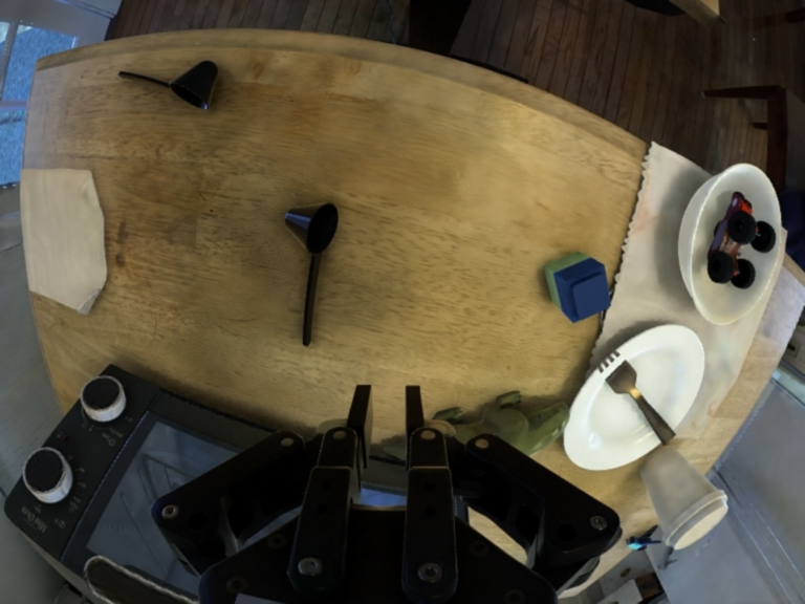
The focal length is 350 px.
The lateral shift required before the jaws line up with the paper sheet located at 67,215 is 314 millimeters to the left.
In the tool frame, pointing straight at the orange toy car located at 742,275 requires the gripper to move up.
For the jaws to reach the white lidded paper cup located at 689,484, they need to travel 325 millimeters to the right, 174 millimeters down and 52 millimeters forward.
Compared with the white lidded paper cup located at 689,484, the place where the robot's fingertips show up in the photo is higher.
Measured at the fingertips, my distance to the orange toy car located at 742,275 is 323 millimeters.
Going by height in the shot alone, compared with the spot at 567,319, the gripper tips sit lower.
